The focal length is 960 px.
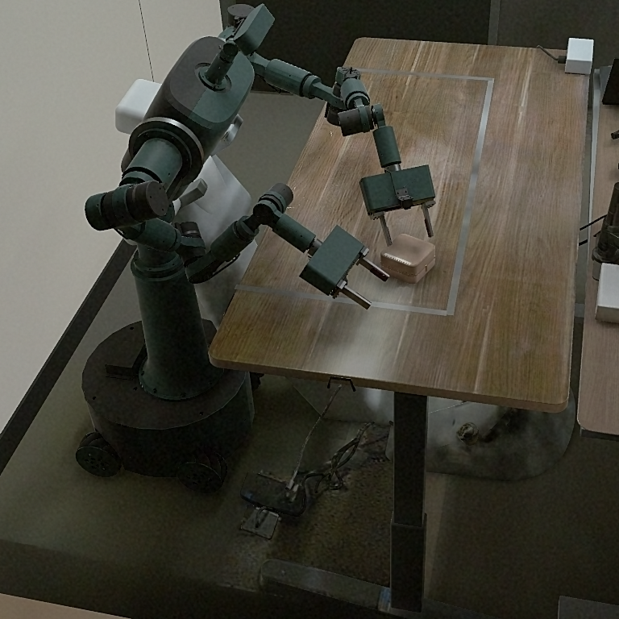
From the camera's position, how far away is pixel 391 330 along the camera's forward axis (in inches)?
78.88

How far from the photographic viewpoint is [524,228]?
224.1 centimetres

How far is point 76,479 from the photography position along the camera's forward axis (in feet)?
9.403

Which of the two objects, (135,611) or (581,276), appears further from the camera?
(581,276)

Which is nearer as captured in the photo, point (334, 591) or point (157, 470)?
point (334, 591)

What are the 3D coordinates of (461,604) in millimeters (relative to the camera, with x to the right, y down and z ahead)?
(394, 766, 2482)

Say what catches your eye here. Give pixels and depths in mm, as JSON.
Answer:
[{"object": "beige-pink box", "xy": [409, 257], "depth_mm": 2101}]

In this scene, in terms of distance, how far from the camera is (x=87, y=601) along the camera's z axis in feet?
8.369

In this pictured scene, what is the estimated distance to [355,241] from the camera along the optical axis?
2.030 meters

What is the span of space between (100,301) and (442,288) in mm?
1708

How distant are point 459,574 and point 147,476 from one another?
95.6cm

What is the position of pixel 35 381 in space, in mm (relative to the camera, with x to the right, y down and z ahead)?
(-871, 230, 3048)

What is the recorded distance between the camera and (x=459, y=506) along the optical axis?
271.6 centimetres

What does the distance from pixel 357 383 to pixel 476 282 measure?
39.1cm

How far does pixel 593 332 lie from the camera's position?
6.647 ft

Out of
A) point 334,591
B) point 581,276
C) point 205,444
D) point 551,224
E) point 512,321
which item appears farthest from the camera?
point 581,276

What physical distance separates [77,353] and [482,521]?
1.484 metres

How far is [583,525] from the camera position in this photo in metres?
2.646
